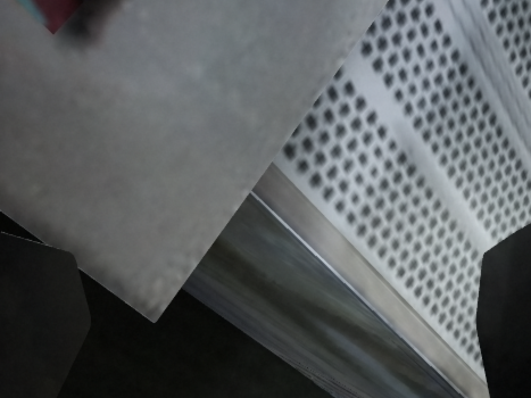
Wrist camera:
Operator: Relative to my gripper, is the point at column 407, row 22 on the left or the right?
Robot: right
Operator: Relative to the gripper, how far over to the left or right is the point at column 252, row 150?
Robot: left 1.2 centimetres
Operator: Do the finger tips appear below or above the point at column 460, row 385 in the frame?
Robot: above
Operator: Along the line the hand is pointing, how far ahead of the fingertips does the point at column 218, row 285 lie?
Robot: about 26.2 centimetres
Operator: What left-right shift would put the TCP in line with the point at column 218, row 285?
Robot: left 7.5 centimetres
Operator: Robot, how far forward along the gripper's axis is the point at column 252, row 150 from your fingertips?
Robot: about 6.0 centimetres
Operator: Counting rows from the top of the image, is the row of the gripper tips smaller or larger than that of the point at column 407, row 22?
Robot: larger
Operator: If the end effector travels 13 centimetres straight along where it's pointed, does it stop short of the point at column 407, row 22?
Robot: no
